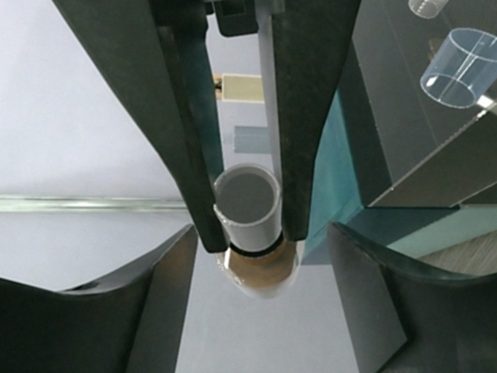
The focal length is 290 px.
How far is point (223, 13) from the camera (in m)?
0.19
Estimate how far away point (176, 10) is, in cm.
7.9
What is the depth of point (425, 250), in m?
0.35
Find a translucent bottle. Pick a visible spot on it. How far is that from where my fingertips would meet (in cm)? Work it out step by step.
Where the fingertips would meet: at (265, 217), depth ≈ 14.3 cm
Translucent bottle: at (244, 145), depth ≈ 41.0 cm
Ahead = object depth - fingertip depth = 41.0 - 14.3 = 26.7 cm
Right of the fingertips ≈ -2.8 cm
Down from the fingertips ≈ -5.3 cm
Straight-line distance = √(ahead² + right² + down²) = √(26.7² + (-2.8)² + (-5.3)²) = 27.4 cm
